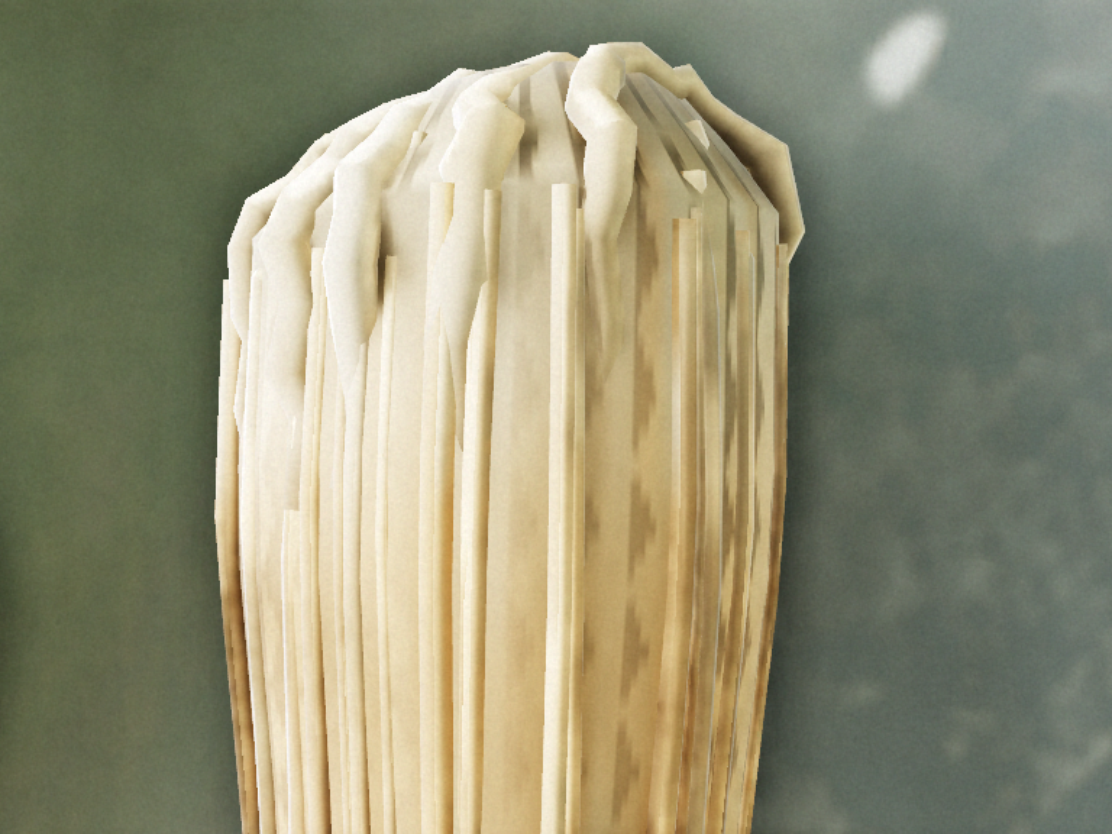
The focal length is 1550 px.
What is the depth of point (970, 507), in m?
0.13
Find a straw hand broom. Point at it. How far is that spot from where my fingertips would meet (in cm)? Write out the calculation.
Where the fingertips would meet: at (609, 522), depth ≈ 10.5 cm
Straw hand broom: at (493, 411), depth ≈ 9.0 cm
Ahead = object depth - fingertip depth = 9.0 - 10.5 = -1.5 cm
Right of the fingertips ≈ -0.7 cm
Down from the fingertips ≈ -0.7 cm
Straight-line distance = √(ahead² + right² + down²) = √((-1.5)² + (-0.7)² + (-0.7)²) = 1.8 cm
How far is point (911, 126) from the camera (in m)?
0.13
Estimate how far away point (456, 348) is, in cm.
9.0
